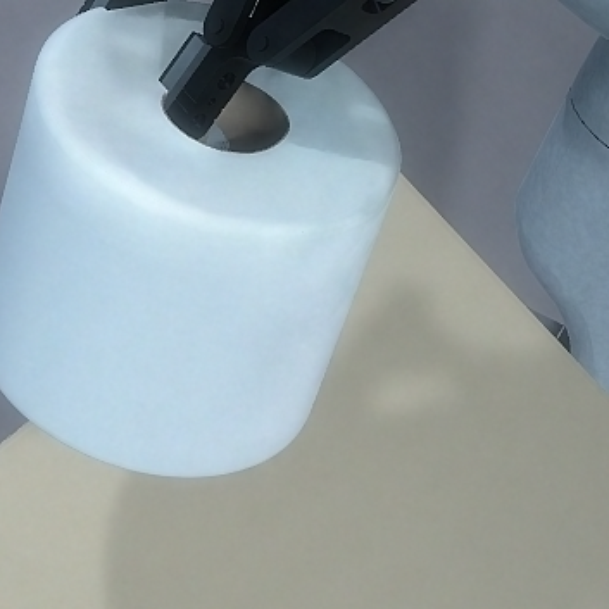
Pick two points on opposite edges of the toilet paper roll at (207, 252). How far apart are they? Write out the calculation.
Real size ~ 11.2 cm
Endpoints: (8, 177), (349, 306)
Apparent size = sqrt((349 - 8)**2 + (306 - 177)**2) = 365 px
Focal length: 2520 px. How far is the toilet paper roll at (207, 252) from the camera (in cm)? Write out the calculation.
Distance = focal length * real size / apparent size = 2520 * 11.2 / 365 = 77.3 cm
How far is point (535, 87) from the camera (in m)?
1.84
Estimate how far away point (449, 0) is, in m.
1.86
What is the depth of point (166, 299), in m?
0.75
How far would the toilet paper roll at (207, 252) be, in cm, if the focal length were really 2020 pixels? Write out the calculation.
Distance = focal length * real size / apparent size = 2020 * 11.2 / 365 = 62.0 cm
